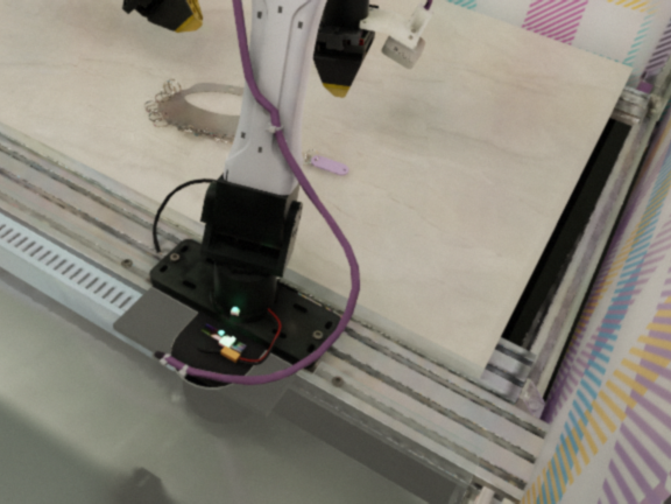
(1) Which is nearer to us in this shot, pixel (396, 229) or pixel (172, 294)?
Solution: The nearer one is pixel (172, 294).
(2) what depth is pixel (600, 114) at
(in inches)
Solution: Maybe 41.9 in.
(3) What is the true 3D distance from the grey metal plate at pixel (190, 123) to pixel (172, 294)? (in inches)
Solution: approx 11.4 in
(4) i need the depth for the grey metal plate at pixel (190, 123)
(in inches)
Solution: Maybe 36.3 in.
(5) Is it pixel (502, 71) or pixel (354, 36) that's farther from the camera?
Solution: pixel (502, 71)
(6) What is the distance between pixel (571, 60) and pixel (219, 68), measured point to point? (in inches)
Solution: Estimated: 22.3 in.
